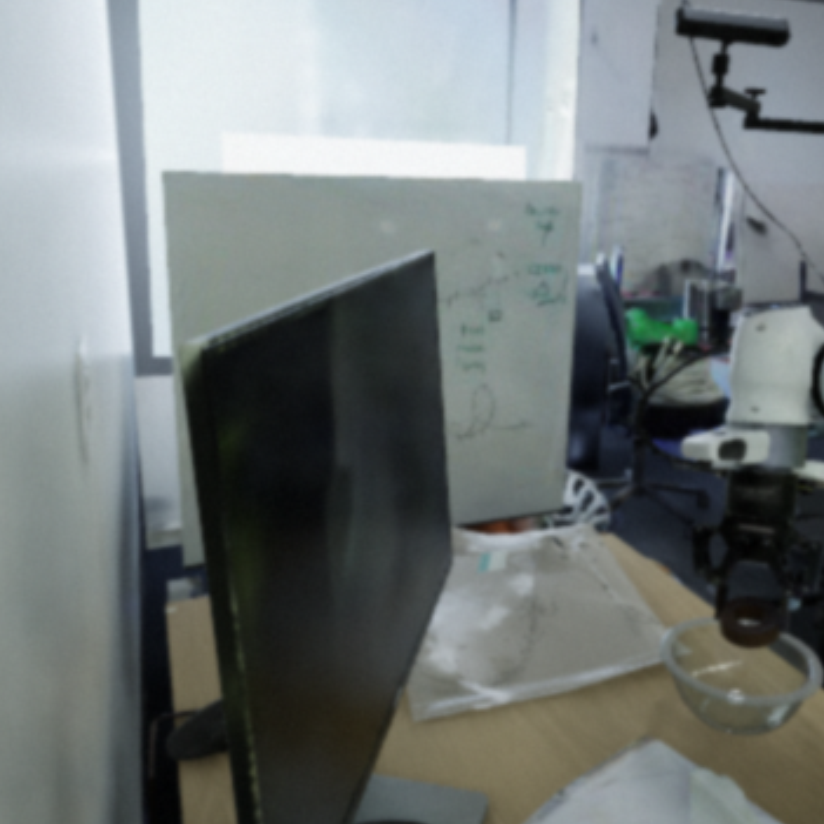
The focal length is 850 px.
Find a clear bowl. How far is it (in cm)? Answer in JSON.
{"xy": [733, 707], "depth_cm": 89.1}
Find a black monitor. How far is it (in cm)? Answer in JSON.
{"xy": [365, 454], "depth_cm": 60.9}
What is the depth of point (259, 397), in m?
0.422
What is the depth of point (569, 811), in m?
0.735
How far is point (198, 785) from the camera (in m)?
0.838
